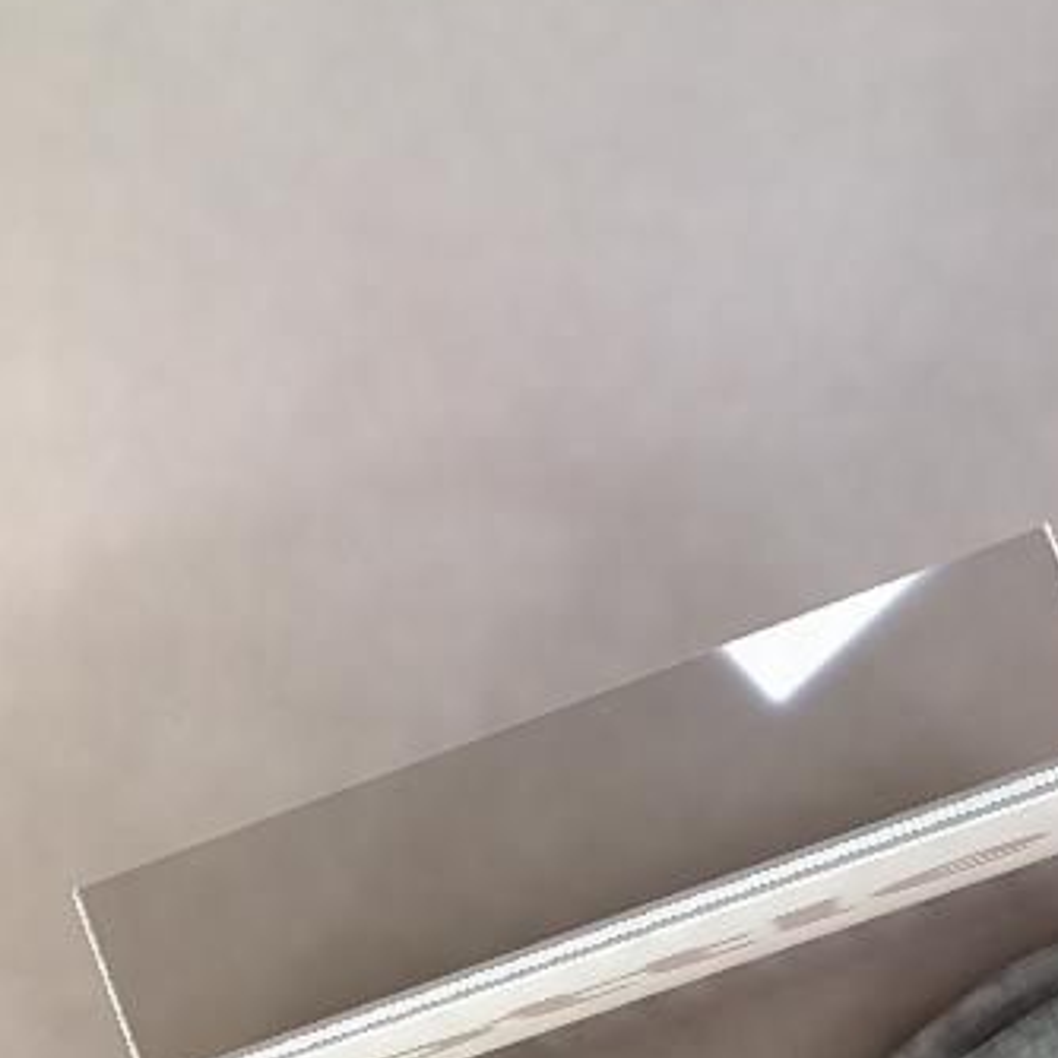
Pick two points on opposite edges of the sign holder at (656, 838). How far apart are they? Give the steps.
True size ≈ 3.4 cm
Opposite edges: (601, 690), (707, 975)
Size in the image = √((707 - 601)² + (975 - 690)²) = 304 px
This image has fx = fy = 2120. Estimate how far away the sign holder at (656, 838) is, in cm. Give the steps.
Distance = focal length × true size / size in the image = 2120 × 3.4 / 304 = 23.7 cm
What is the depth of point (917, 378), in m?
0.240
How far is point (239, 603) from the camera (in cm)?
25.4
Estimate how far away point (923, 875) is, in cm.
20.2
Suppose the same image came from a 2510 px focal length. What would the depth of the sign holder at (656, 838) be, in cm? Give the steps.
Distance = focal length × true size / size in the image = 2510 × 3.4 / 304 = 28.1 cm
